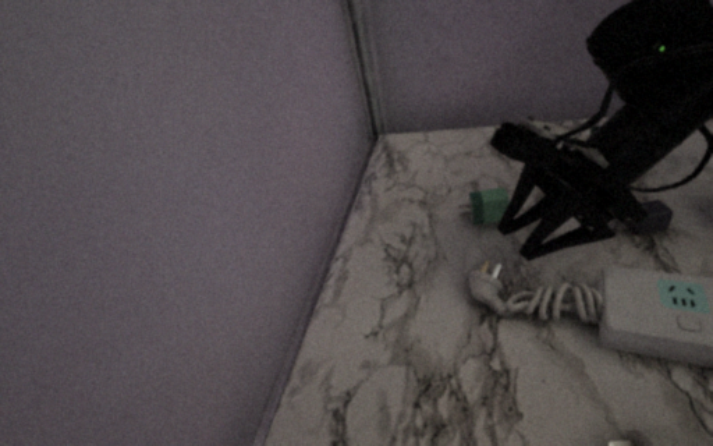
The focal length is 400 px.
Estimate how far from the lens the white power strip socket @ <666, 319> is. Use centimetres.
Looks like 34.4 centimetres.
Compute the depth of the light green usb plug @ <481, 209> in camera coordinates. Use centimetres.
It's roughly 50.9 centimetres from the lens.
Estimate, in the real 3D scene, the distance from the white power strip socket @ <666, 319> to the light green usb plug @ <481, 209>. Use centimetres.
That's roughly 22.2 centimetres.
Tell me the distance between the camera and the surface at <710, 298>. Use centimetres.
It's 35.0 centimetres away.
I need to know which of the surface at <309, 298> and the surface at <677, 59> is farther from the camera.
The surface at <309, 298> is deeper.
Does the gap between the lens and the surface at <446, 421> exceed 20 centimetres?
Yes.
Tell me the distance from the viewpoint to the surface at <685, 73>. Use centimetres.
The surface at <685, 73> sits about 30.4 centimetres away.
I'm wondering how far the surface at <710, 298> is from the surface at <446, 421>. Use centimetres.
Best guess: 25.7 centimetres.
